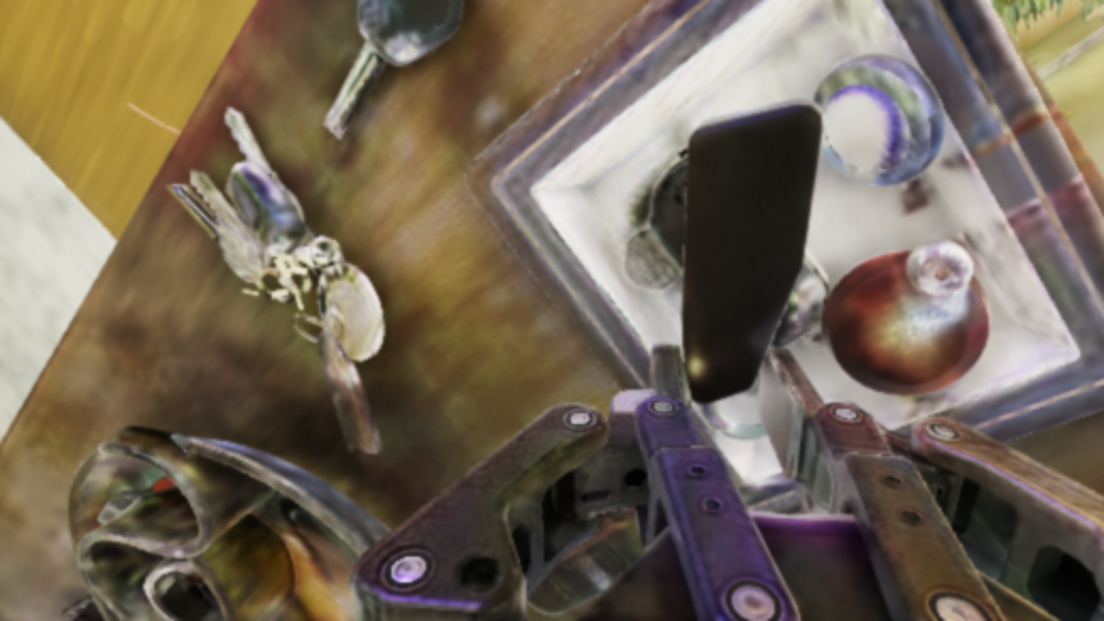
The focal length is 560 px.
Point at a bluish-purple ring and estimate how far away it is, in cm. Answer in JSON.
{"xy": [865, 105], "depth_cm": 14.6}
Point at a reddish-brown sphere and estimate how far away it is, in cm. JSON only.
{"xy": [936, 320], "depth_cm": 15.6}
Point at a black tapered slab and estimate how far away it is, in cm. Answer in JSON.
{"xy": [734, 288], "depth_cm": 14.5}
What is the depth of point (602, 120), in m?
0.17
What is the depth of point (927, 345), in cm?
15.9
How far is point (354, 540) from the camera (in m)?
0.24
